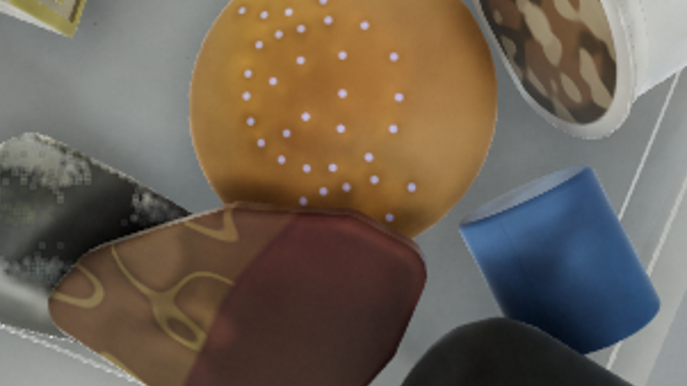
<question>Report the depth value at the spot at (220, 119). [m]</question>
<answer>I'd estimate 0.137 m.</answer>
<question>Compute the depth of the brown toy steak @ (265, 275) in camera coordinates. [m]</question>
<answer>0.131 m or so.</answer>
<question>Which is closest to the camera between the toy burger bun @ (343, 119) and the white container @ (615, 10)?</question>
<answer>The white container is closer to the camera.</answer>
